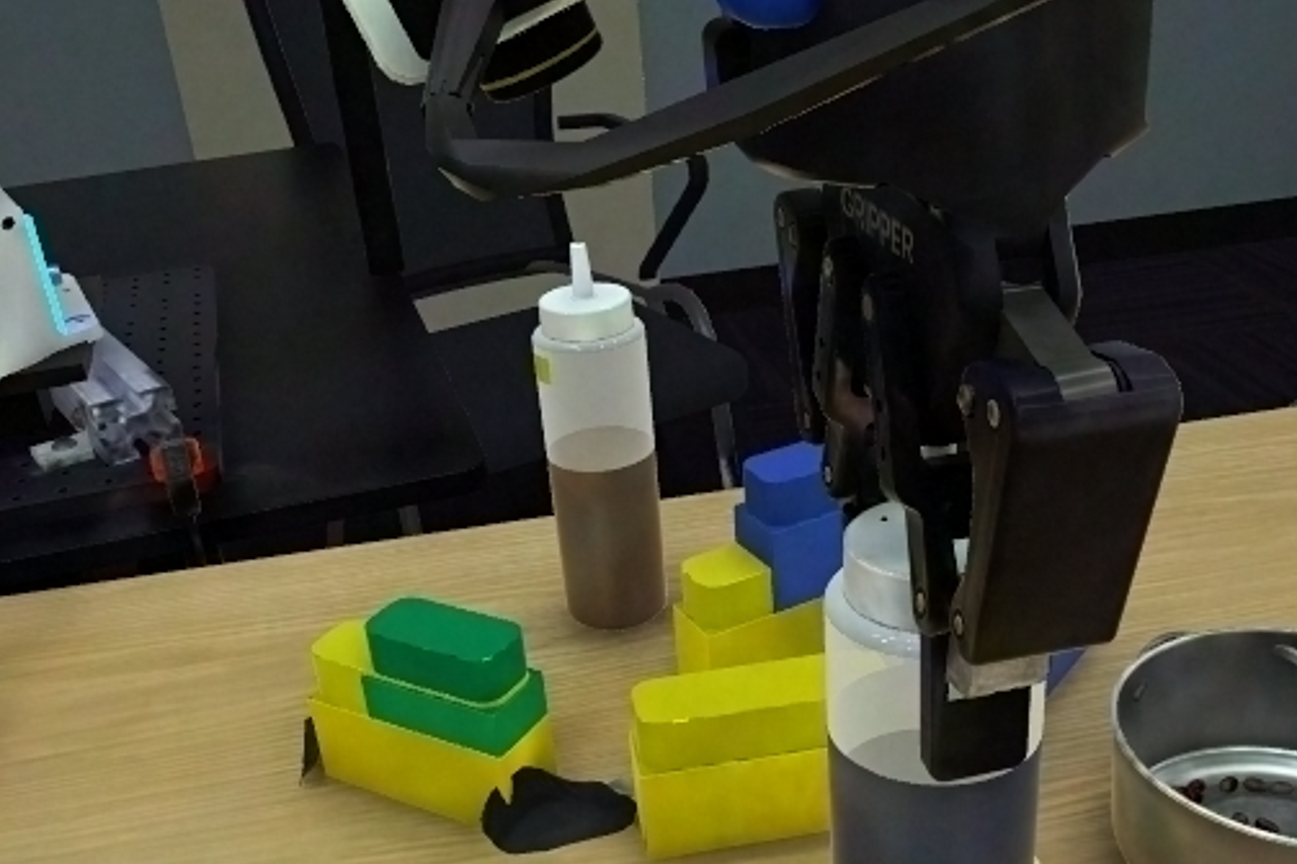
> I'd like to know the width of the sauce bottle at x=604, y=437.
4.8 cm.
> How much jaw opening does the green toy block at x=431, y=628 require?
4.8 cm.
> What's the depth to the metal pot at x=1277, y=689?
50.8 cm.
> Quick question, how long is the green toy block at x=431, y=628?
6.8 cm.
